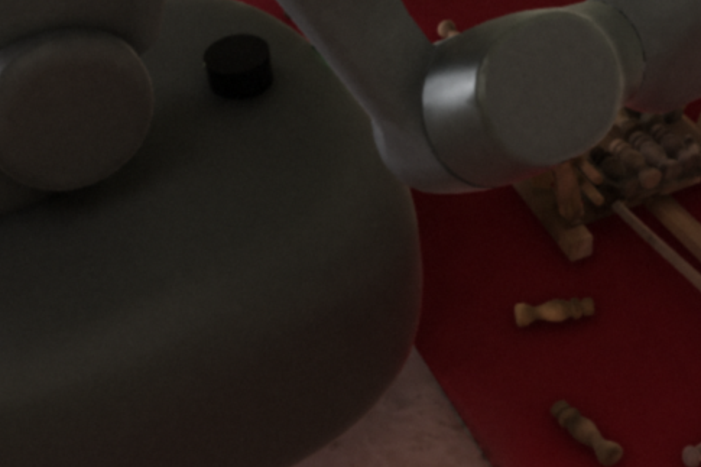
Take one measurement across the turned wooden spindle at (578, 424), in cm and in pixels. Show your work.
Real size ≈ 7.6 cm
Opposite edges: (555, 403), (617, 461)
Apparent size = √((617 − 555)² + (461 − 403)²) = 85 px
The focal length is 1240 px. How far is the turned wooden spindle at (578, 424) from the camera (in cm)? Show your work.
Distance from the camera = focal length × real size ÷ apparent size = 1240 × 7.6 ÷ 85 = 110.9 cm
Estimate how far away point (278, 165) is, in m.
1.04
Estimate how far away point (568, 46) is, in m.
0.69
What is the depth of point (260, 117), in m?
1.09
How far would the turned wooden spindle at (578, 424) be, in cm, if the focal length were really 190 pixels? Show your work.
Distance from the camera = focal length × real size ÷ apparent size = 190 × 7.6 ÷ 85 = 17.0 cm
